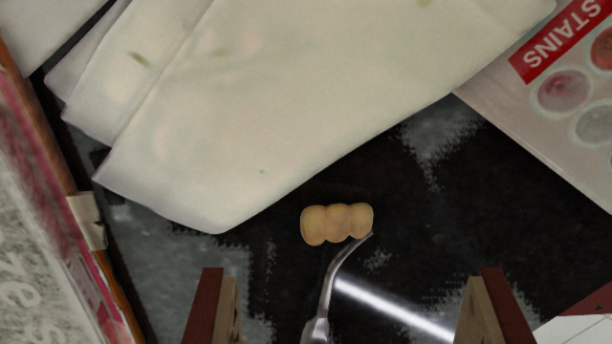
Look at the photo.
Query: In gripper-forward terms, how far away is the tan dental crown from the tips?
Result: 4.6 centimeters
Query: Fingertips to the metal tweezers, what's the distance?
Result: 7.7 centimeters
Query: How far forward, along the gripper's axis, is the spot at pixel 245,109 from the tips of the jaws?
Result: 4.1 centimeters
